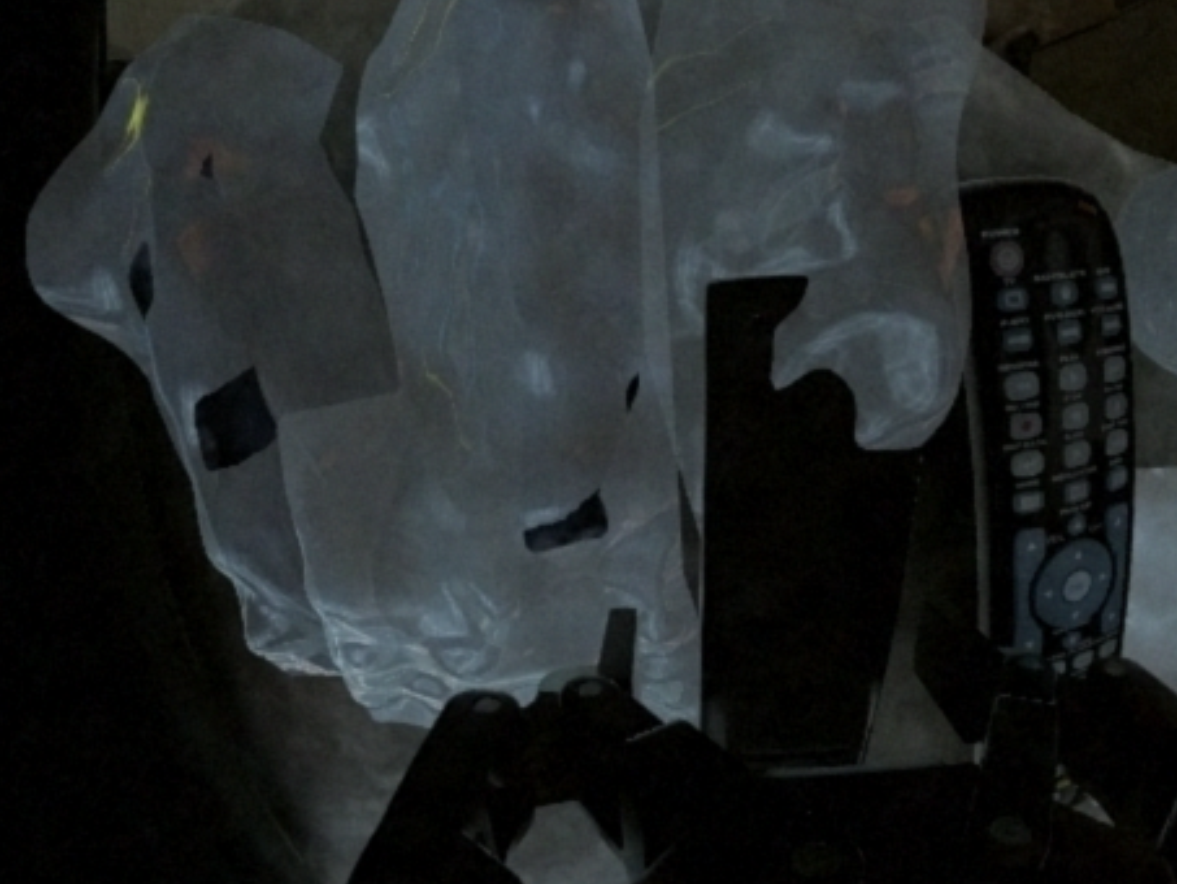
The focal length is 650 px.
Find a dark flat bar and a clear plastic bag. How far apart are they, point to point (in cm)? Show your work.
Dark flat bar: pixel (843, 557), depth ≈ 14.6 cm
Clear plastic bag: pixel (515, 542), depth ≈ 11.7 cm
Gap in the image plane ≈ 6.7 cm
Depth gap = 14.6 - 11.7 = 2.9 cm
Distance = √(gap in the image plane² + depth gap²) = √(6.7² + 2.9²) = 7.3 cm
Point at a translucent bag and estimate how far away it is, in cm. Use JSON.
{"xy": [785, 14], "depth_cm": 8.7}
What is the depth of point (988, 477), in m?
0.145
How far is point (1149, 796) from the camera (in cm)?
9.3
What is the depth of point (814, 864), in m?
0.067
